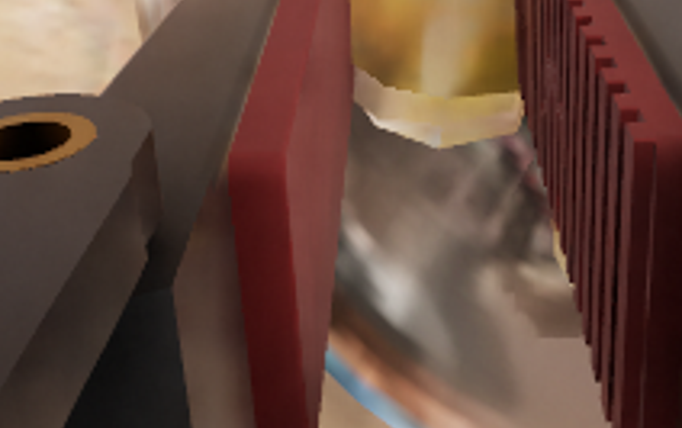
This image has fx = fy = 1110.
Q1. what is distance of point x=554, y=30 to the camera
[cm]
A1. 8.8 cm

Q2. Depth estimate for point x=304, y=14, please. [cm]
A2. 7.9 cm

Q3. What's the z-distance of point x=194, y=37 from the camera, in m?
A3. 0.073 m

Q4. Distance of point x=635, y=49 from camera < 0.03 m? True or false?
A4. false

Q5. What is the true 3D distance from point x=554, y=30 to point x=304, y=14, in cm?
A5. 2.2 cm

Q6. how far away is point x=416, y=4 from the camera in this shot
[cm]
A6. 12.0 cm

